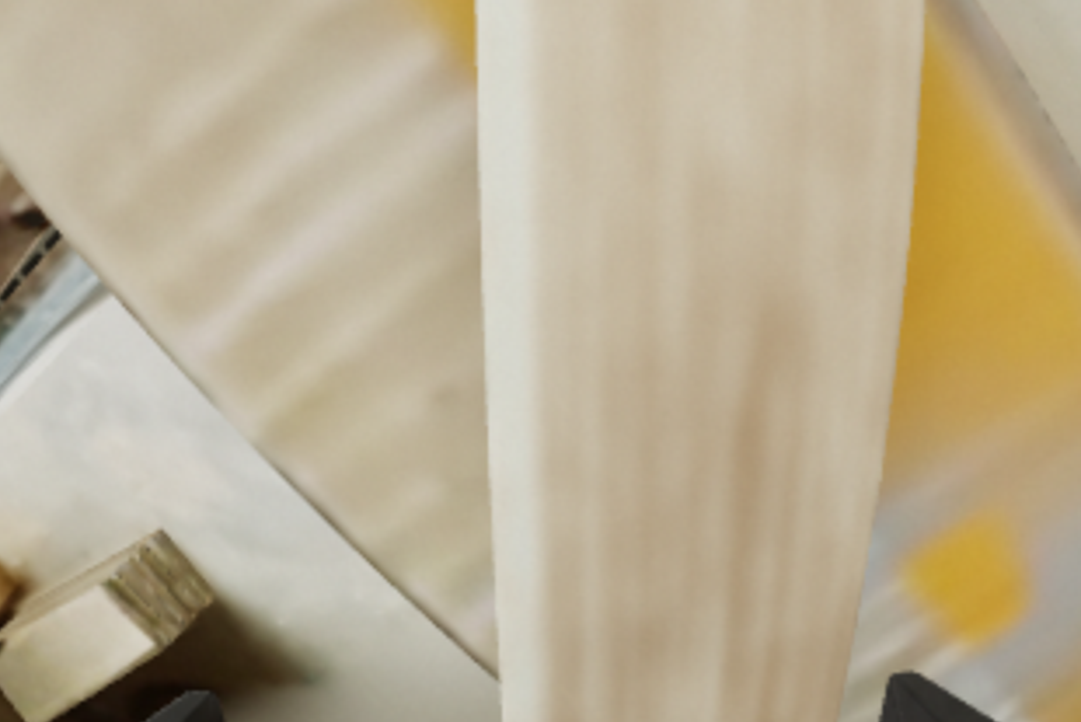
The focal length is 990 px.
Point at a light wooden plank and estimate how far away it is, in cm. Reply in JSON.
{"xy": [723, 193], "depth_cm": 10.4}
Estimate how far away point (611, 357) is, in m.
0.110
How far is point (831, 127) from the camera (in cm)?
10.3
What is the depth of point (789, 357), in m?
0.110
